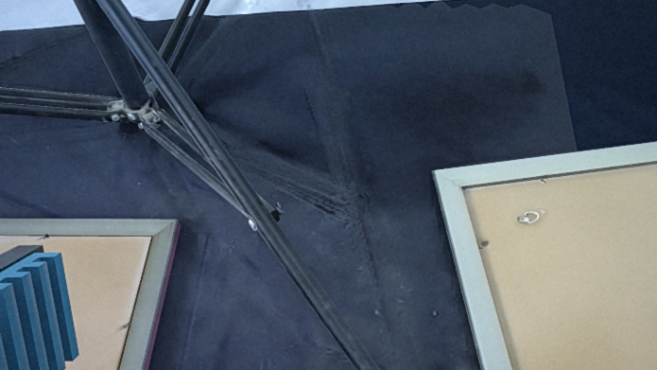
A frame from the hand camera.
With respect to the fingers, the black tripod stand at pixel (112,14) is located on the left.
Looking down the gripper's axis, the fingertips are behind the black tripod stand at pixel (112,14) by sixteen inches.
